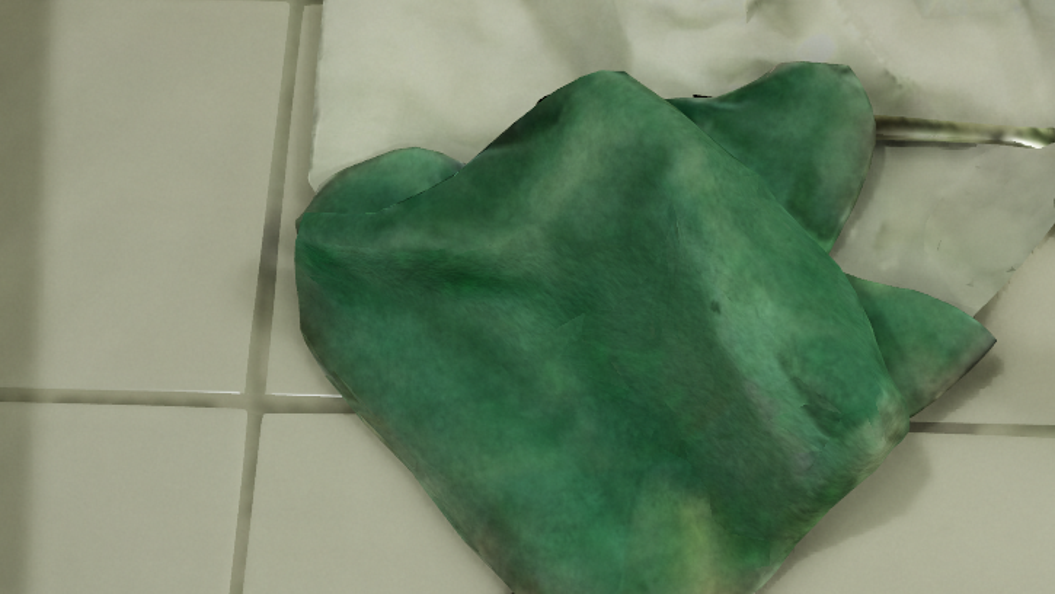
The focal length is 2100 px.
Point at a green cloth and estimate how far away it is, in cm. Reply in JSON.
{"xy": [646, 380], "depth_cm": 47.5}
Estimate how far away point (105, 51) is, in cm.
53.9
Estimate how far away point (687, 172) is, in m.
0.453
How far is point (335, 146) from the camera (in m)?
0.519
